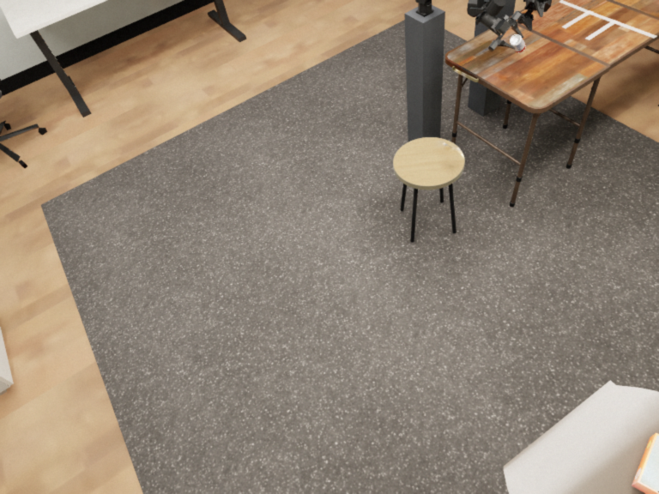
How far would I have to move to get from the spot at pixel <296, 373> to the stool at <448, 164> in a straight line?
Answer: 4.0 ft
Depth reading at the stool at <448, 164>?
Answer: 7.5 ft
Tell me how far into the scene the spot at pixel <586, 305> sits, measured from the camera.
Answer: 7.3 ft
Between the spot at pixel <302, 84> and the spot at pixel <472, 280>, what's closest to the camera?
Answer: the spot at pixel <472, 280>
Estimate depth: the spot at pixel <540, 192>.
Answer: 8.8 ft
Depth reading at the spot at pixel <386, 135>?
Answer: 10.3 ft
